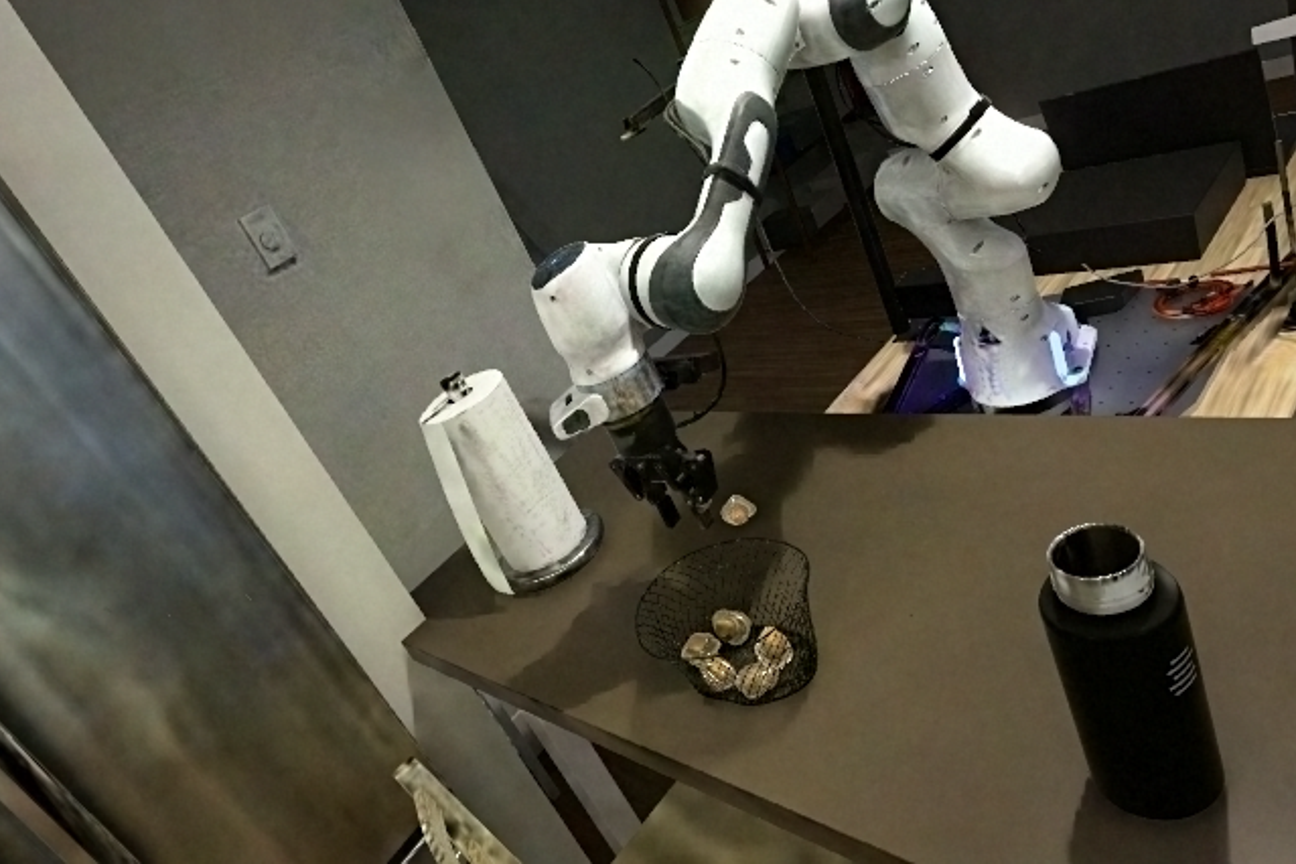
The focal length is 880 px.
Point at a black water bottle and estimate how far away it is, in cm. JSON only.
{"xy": [1118, 597], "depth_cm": 58.2}
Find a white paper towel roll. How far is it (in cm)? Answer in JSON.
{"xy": [510, 471], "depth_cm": 126.4}
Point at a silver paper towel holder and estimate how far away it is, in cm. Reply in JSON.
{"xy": [589, 548], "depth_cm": 132.7}
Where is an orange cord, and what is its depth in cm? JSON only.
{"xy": [1221, 301], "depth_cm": 130.5}
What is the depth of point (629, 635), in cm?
113.8
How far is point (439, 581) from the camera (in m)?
1.50
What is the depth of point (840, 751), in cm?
84.1
